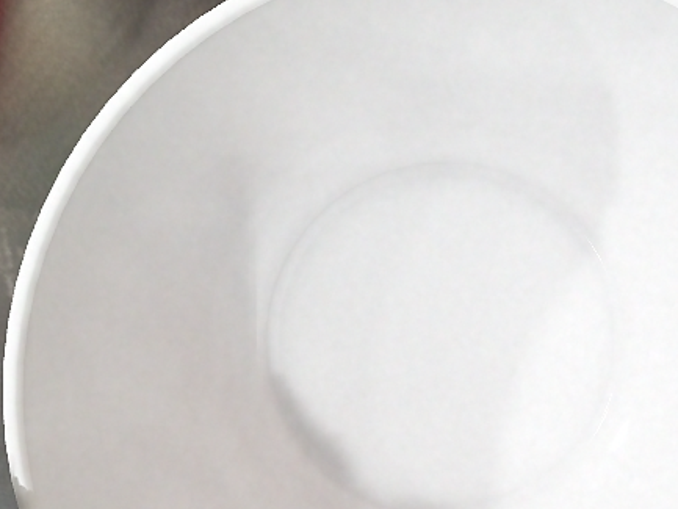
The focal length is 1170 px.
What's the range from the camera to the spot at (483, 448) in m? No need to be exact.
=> 0.16
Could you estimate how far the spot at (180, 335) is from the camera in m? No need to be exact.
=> 0.15
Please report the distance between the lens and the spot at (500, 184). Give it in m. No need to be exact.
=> 0.16
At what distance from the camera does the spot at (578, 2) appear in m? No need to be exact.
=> 0.12
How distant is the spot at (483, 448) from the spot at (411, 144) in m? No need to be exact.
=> 0.04
